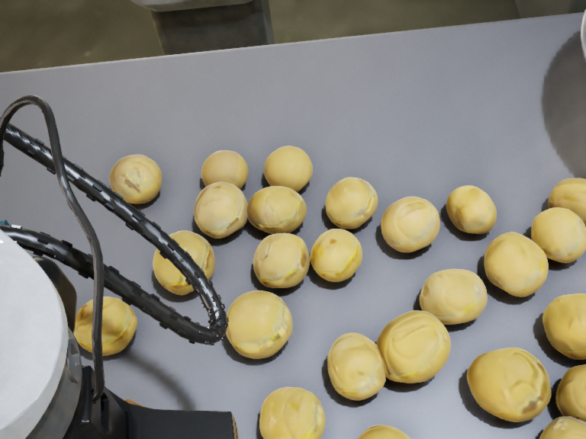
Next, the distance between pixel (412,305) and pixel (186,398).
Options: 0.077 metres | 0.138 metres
0.138 metres

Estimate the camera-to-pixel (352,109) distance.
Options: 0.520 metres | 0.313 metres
0.520 metres

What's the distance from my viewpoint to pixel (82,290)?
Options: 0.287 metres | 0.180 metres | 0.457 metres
0.457 metres

